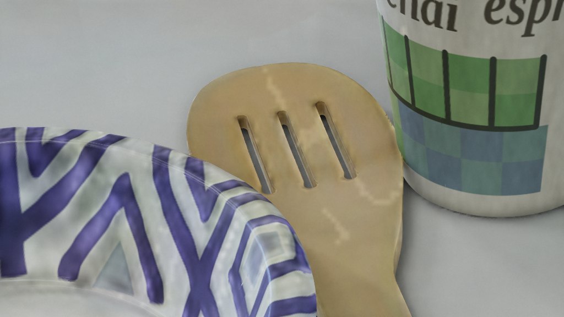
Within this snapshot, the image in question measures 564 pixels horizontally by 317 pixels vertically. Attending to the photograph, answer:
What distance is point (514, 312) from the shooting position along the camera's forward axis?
455 millimetres

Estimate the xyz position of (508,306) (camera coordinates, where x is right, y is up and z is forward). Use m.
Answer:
(0.060, -0.039, 0.457)

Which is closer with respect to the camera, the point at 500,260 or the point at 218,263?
the point at 218,263

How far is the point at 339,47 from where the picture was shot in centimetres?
57.4

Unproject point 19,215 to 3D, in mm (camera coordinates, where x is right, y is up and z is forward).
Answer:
(-71, -15, 467)

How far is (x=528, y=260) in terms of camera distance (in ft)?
1.554

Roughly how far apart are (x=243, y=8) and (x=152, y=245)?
16.1cm

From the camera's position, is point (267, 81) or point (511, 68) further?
point (267, 81)

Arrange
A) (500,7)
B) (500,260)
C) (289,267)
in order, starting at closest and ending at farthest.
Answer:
(289,267) → (500,7) → (500,260)

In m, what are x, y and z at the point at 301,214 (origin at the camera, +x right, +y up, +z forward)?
(0.005, -0.016, 0.484)

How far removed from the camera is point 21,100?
0.553m

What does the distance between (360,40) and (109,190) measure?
0.473 ft

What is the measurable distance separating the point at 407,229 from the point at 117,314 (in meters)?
0.087

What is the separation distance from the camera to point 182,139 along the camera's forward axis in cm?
53.0

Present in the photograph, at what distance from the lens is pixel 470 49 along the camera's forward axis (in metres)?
0.453

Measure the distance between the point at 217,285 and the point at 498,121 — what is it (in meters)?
0.090

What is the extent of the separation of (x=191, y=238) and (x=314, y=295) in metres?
0.050

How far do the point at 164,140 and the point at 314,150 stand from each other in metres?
0.049

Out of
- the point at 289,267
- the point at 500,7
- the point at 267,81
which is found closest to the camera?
the point at 289,267

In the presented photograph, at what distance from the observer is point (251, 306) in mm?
416

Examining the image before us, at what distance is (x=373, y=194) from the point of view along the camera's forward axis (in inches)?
19.23

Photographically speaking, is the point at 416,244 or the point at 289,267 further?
the point at 416,244

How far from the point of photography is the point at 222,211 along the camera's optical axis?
44.0 cm
